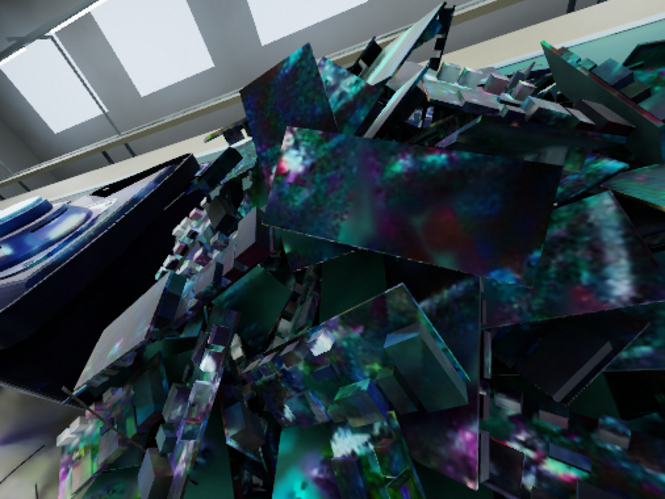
Need depth of the loose circuit board located at column 134, row 335 from the camera. [meters] The loose circuit board located at column 134, row 335 sits about 0.100 m away.
please estimate depth for the dark speaker housing located at column 50, row 269
[meters] 0.147 m from the camera.
Which of the surface at column 16, row 254 and the surface at column 553, row 156 is at the front, depth-wise? The surface at column 553, row 156 is nearer.
Depth to the surface at column 610, row 433, please. [meters] Around 0.083 m.
Range to the surface at column 543, row 292, in meters? The surface at column 543, row 292 sits about 0.090 m away.
